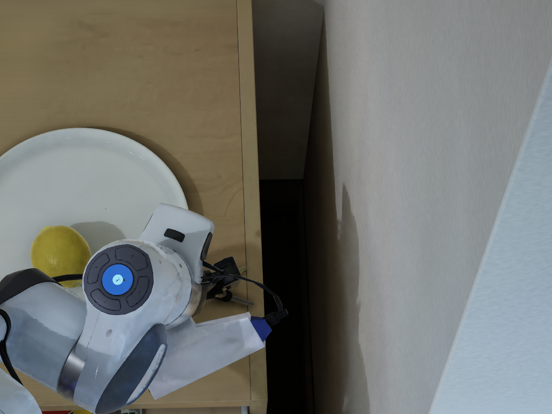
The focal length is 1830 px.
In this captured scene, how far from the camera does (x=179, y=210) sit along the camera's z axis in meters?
1.92

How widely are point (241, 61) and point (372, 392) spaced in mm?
537

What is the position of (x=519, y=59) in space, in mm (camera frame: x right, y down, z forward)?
(142, -86, 1073)

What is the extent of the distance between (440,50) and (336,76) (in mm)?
884

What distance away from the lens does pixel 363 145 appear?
6.441ft

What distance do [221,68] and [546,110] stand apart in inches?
49.75

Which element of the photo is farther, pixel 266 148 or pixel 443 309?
pixel 266 148

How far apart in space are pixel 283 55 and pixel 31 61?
16.85 inches

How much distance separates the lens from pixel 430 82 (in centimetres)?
144.4

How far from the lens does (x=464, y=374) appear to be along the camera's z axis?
139.6 centimetres

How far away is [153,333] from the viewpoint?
1805mm

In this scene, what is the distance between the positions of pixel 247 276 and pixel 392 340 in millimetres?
442

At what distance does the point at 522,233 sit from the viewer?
3.836ft

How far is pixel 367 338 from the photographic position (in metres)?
1.95

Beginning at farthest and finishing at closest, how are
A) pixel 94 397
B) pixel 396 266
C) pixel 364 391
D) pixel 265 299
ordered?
pixel 265 299 > pixel 364 391 > pixel 94 397 > pixel 396 266

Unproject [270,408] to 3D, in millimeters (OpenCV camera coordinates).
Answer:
(-8, 314, 2846)

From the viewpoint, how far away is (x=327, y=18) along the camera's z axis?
7.828 feet

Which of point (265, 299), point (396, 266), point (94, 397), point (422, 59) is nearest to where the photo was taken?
point (422, 59)

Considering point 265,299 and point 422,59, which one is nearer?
point 422,59

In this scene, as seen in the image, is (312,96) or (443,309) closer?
(443,309)

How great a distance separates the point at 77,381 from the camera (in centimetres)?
179.8

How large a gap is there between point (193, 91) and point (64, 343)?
53.7 centimetres

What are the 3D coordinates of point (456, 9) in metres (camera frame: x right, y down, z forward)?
(0.129, -0.141, 1.304)
